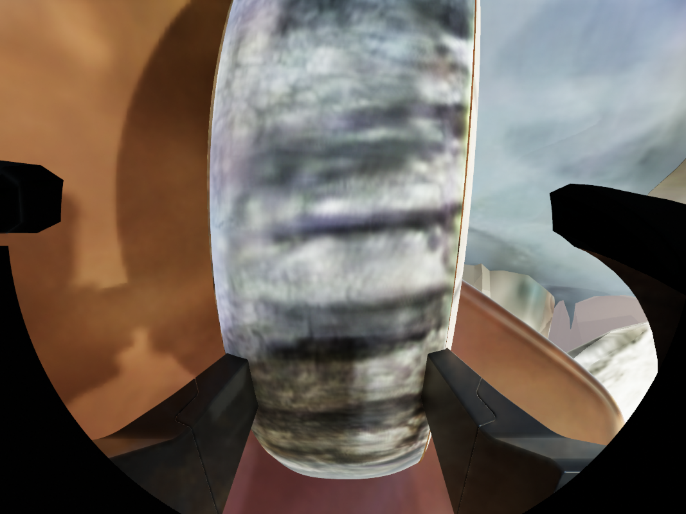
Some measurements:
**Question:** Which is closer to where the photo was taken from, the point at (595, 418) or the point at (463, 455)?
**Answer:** the point at (463, 455)

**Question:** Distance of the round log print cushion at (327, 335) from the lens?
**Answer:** 9.0 centimetres

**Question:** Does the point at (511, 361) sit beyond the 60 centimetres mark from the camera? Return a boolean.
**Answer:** false

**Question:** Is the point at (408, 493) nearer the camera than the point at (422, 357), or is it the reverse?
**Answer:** the point at (422, 357)

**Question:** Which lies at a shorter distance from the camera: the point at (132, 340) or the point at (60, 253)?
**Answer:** the point at (60, 253)

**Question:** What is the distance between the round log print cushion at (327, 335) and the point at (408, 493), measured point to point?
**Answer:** 31.7 centimetres

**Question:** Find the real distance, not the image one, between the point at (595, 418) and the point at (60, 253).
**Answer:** 56.3 centimetres

